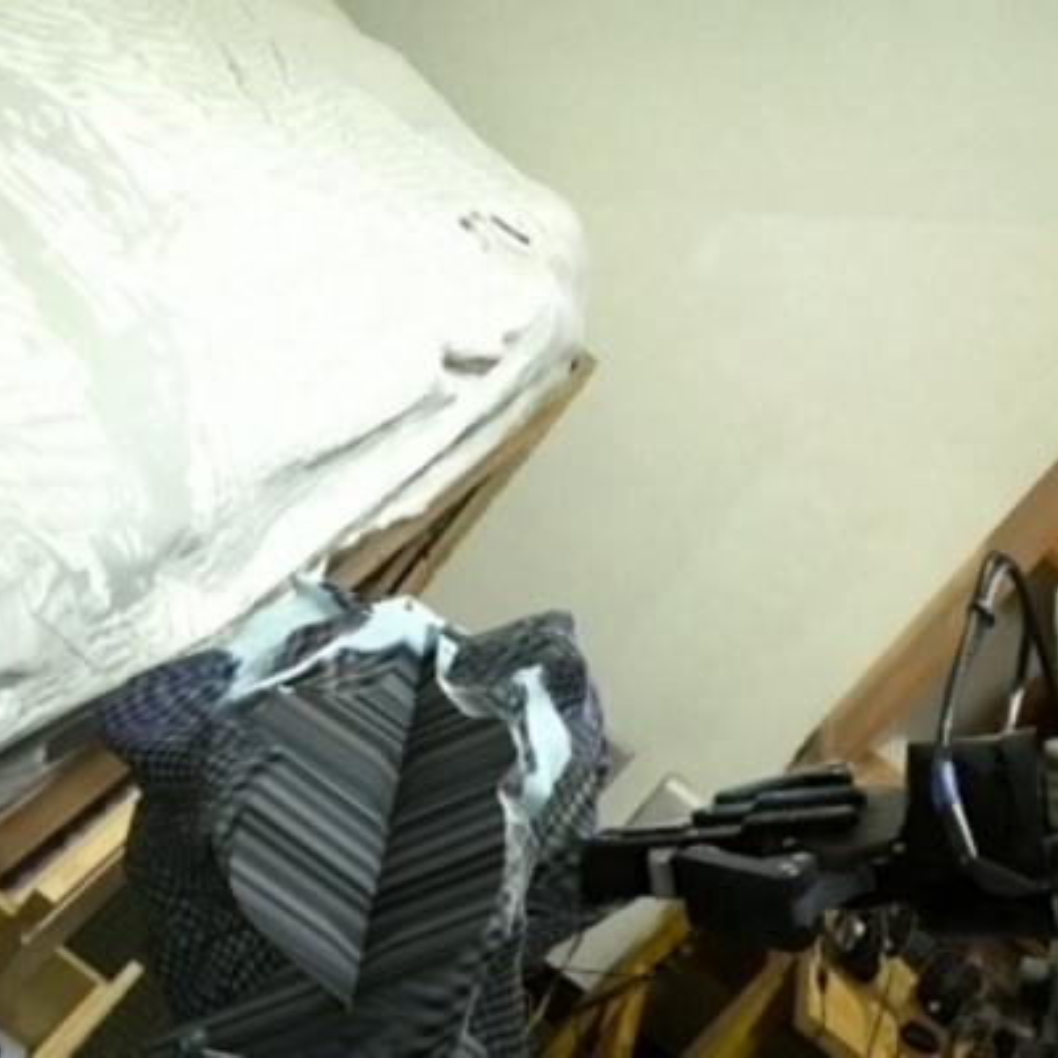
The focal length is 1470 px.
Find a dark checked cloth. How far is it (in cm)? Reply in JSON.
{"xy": [271, 810], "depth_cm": 49.4}
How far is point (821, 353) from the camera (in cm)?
230.0
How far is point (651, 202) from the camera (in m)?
2.267
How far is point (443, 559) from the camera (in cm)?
236.1
